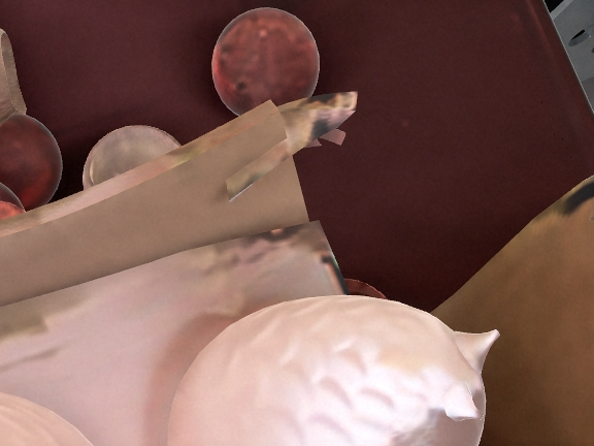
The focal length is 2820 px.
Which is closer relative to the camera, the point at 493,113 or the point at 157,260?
the point at 157,260

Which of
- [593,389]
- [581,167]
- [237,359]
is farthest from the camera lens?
[581,167]

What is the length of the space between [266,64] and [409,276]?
74 mm

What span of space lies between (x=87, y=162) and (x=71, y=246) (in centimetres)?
21.3

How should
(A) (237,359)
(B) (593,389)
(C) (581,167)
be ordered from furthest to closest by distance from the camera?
(C) (581,167)
(B) (593,389)
(A) (237,359)

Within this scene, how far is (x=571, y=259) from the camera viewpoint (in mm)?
661

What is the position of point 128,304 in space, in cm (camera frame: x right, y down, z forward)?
(-3.7, 1.8, 61.9)

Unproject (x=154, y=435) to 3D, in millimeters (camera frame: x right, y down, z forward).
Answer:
(-31, 46, 610)

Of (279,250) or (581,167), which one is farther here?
(581,167)

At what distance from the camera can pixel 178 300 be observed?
24.46 inches

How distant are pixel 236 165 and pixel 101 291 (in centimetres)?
4.5

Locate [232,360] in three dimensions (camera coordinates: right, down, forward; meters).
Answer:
(-0.014, 0.029, 0.594)

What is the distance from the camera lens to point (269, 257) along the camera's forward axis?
628mm

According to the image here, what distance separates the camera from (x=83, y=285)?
2.029 feet

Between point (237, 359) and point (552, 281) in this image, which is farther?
point (552, 281)

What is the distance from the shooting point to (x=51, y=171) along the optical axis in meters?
0.796

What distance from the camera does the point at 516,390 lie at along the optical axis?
0.692 metres

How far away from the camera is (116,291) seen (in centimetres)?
61.9

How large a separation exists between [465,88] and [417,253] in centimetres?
5.3

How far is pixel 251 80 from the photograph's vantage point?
80.6cm

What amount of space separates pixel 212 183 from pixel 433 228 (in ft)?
0.746

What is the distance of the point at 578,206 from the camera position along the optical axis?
653 mm
